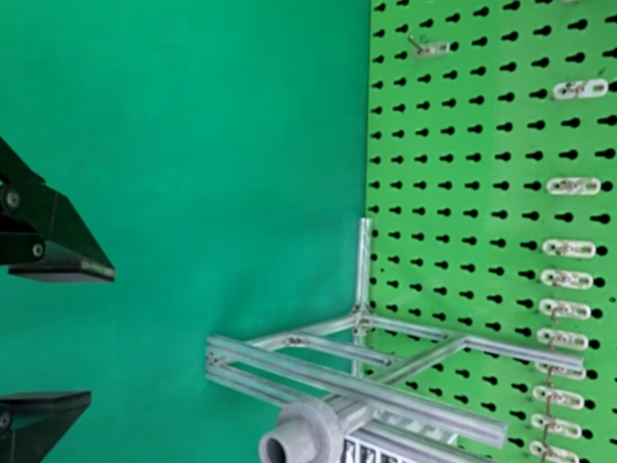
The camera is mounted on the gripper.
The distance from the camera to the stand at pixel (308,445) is 421 mm.
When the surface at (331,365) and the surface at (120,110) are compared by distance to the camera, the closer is the surface at (120,110).
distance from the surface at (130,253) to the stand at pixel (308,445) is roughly 304 mm
